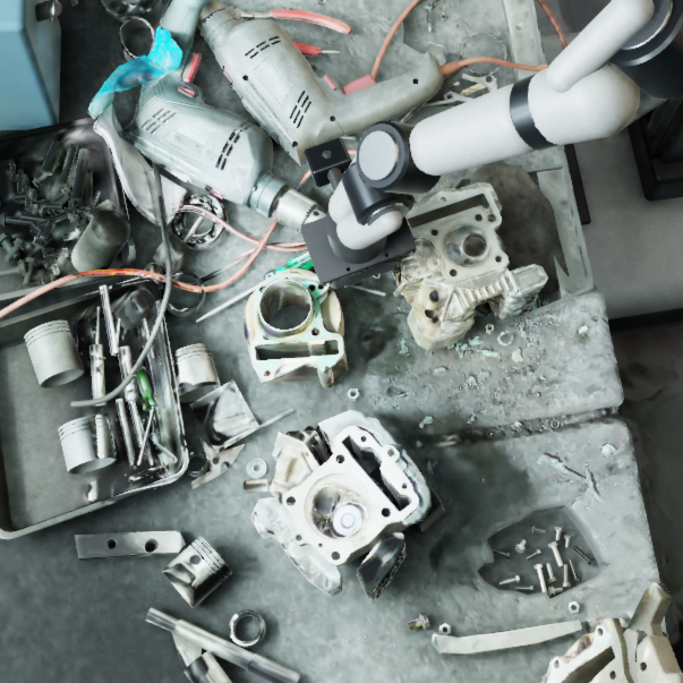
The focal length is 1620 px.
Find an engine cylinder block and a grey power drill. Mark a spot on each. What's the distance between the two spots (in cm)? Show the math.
Engine cylinder block: at (322, 334), depth: about 163.0 cm
Grey power drill: at (302, 103), depth: about 174.5 cm
Gap across the image: about 23.6 cm
Depth gap = 174.5 - 163.0 = 11.5 cm
Distance = sqrt(gap across the image^2 + depth gap^2) = sqrt(23.6^2 + 11.5^2) = 26.3 cm
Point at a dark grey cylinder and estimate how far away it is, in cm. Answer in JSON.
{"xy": [99, 247], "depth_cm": 165.7}
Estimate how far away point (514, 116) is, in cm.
136.3
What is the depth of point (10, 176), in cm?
173.0
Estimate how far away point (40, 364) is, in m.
1.627
